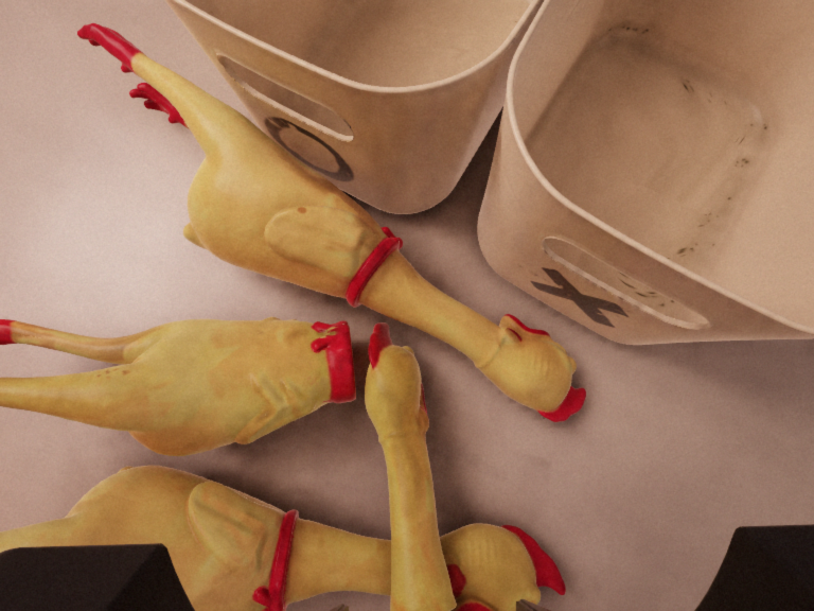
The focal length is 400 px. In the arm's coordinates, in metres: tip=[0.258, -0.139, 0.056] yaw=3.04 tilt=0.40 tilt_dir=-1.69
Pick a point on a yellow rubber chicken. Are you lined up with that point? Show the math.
Yellow rubber chicken: pixel (231, 363)
Where the gripper would land: (424, 529)
Offset right in the picture ≈ -0.099 m
Offset up in the picture ≈ 0.088 m
Picture right, in the arm's axes = (cos(yaw), sin(yaw)) = (cos(3.04), sin(3.04)) = (-0.995, 0.101)
Picture up, in the arm's axes = (-sin(yaw), cos(yaw)) = (-0.101, -0.995)
Move = offset right · picture right + offset up · picture up = -0.099 · (-0.995, 0.101) + 0.088 · (-0.101, -0.995) = (0.090, -0.098) m
Target = tip + move = (0.258, -0.139) + (0.090, -0.098) = (0.348, -0.237) m
Length of the move = √(0.090² + (-0.098)²) = 0.133 m
Lined up (within 0.02 m)? 0.133 ≥ 0.02, so no
